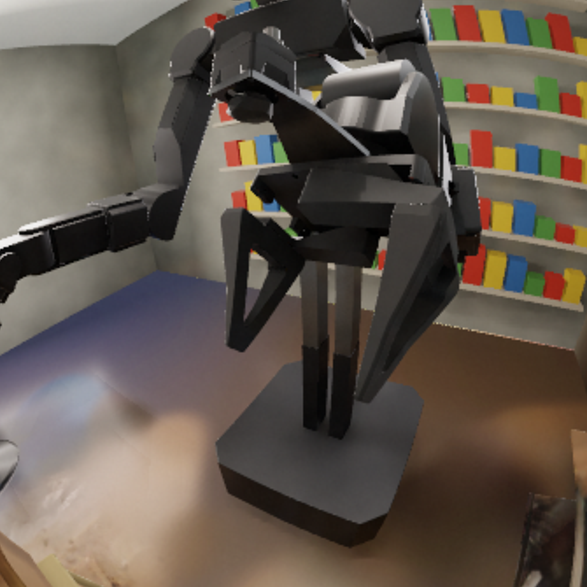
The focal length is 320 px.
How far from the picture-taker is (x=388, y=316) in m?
0.119

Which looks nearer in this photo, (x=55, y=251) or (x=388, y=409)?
(x=55, y=251)

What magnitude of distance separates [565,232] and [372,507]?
62.46 inches

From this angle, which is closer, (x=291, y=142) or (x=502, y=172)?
(x=291, y=142)

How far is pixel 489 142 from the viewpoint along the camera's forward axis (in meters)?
1.312

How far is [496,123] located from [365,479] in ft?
5.683

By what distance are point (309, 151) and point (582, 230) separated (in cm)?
189.3

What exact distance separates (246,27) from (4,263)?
1.885 ft

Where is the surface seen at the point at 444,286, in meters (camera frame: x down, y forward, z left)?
(-0.003, 0.143, -0.072)

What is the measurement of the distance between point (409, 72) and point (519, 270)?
1777mm

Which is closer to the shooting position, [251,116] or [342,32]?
[251,116]

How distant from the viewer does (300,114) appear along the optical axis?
0.125 m

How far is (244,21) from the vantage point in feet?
1.461

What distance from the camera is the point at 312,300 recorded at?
0.820 metres

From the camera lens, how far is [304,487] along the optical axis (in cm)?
83.6

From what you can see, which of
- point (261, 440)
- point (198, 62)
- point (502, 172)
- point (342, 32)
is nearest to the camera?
point (342, 32)

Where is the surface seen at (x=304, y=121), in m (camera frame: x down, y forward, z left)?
(-0.075, 0.130, -0.007)

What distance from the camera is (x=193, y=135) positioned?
0.562 metres

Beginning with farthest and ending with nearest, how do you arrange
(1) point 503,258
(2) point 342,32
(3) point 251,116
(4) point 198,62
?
(1) point 503,258
(4) point 198,62
(2) point 342,32
(3) point 251,116

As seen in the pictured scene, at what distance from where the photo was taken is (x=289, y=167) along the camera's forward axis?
6.51 inches

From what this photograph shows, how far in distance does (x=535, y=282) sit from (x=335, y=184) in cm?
188.7

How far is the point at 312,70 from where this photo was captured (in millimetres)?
563

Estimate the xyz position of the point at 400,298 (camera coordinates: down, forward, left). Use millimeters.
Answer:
(2, 117, -40)
